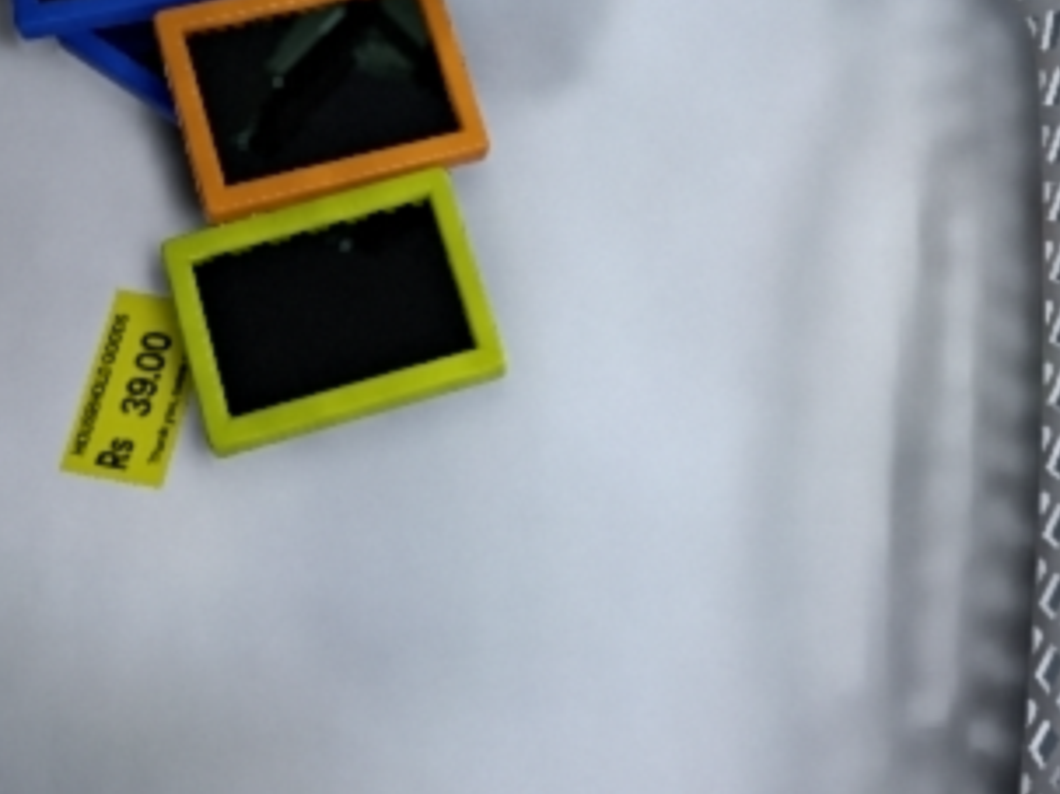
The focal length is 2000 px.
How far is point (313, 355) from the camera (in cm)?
34.7
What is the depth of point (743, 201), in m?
0.37
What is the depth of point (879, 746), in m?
0.32
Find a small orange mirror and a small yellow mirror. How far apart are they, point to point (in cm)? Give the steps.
Small orange mirror: pixel (306, 120), depth ≈ 36.2 cm
Small yellow mirror: pixel (302, 316), depth ≈ 35.0 cm
Difference across the image ≈ 3.5 cm
Depth difference = 36.2 − 35.0 = 1.2 cm
Total distance = √(difference across the image² + depth difference²) = √(3.5² + 1.2²) = 3.7 cm
